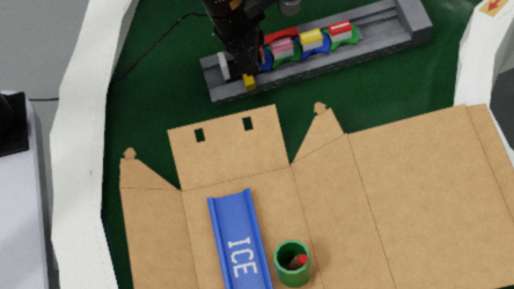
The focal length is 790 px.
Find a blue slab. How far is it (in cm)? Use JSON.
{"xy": [237, 221], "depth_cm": 108.8}
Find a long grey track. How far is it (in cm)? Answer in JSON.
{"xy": [399, 21], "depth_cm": 119.5}
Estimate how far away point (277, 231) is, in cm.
108.0
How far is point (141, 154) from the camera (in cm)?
118.3
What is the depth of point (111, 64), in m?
1.228
